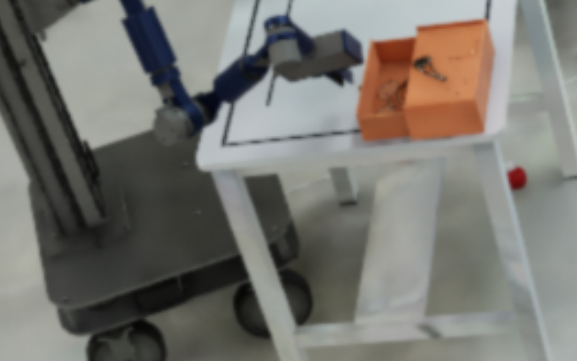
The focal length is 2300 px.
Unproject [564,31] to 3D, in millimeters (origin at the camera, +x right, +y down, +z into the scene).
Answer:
(699, -376, 5796)

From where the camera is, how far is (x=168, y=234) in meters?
5.035

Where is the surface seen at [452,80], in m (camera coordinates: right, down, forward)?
(0.312, -0.191, 4.372)

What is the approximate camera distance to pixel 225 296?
17.649ft

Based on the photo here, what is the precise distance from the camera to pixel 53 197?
5022 mm

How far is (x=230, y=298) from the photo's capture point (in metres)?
5.370

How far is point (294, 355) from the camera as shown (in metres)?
4.883

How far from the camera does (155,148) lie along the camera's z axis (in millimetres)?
5276

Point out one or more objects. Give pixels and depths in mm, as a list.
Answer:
- orange storage box (415, 119): 4354 mm

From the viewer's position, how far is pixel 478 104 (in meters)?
4.327

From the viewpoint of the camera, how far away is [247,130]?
4544mm
